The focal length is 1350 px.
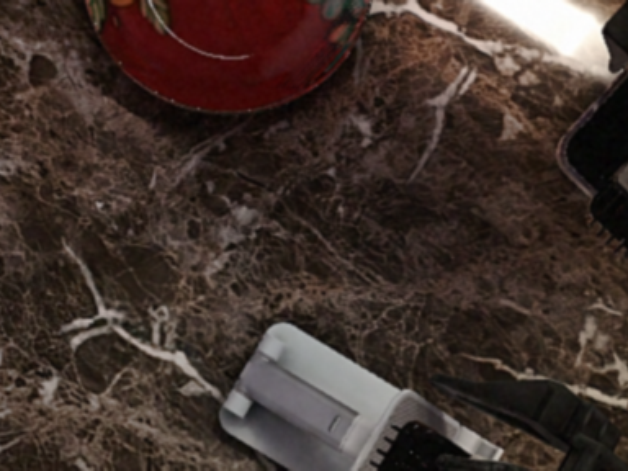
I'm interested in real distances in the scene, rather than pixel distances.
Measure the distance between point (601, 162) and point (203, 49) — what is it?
0.22 meters

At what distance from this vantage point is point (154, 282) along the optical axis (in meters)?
0.72

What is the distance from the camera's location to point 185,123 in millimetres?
725

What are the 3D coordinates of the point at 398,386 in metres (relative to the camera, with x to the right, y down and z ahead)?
(0.045, 0.081, 0.718)

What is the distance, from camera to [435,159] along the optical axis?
0.73 metres

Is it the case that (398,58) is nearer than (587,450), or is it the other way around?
(587,450)

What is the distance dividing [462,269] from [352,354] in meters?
0.07

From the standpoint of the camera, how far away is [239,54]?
72.5 centimetres

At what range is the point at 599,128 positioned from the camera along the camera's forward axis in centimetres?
72.4

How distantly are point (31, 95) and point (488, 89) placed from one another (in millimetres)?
247

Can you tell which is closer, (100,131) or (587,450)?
(587,450)

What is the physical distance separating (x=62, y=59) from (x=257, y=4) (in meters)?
0.11

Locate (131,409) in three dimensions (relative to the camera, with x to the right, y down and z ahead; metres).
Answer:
(-0.096, 0.092, 0.710)

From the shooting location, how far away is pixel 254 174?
72.5 centimetres

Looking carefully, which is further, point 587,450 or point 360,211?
point 360,211

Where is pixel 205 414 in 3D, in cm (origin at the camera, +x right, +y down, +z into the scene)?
(-5.8, 9.5, 71.2)

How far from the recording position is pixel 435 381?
63.5cm

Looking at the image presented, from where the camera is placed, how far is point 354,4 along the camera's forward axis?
72.0 centimetres

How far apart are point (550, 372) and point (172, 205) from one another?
0.22 metres

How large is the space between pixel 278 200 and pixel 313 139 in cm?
3.8

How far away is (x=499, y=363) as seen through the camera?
722mm
